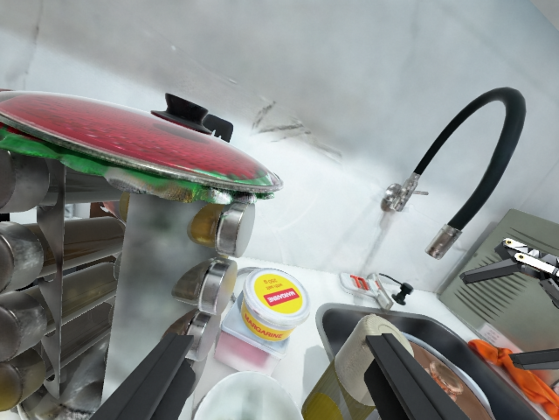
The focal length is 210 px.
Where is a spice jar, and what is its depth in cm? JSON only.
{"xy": [216, 286], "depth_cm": 16.2}
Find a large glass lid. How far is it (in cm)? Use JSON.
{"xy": [110, 137], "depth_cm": 11.6}
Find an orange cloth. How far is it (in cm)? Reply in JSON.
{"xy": [534, 391], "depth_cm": 49.2}
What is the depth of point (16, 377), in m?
0.164
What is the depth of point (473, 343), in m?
0.595
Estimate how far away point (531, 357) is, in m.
0.220
